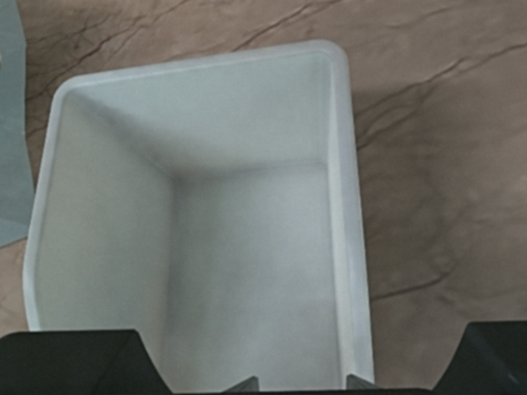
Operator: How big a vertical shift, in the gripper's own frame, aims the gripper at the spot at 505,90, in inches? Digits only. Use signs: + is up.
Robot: 4.0
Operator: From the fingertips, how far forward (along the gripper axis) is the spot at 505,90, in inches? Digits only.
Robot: 9.6
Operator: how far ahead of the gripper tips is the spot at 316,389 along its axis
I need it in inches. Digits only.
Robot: 3.7
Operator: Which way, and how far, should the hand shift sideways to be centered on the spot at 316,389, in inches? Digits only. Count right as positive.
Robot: 0.5
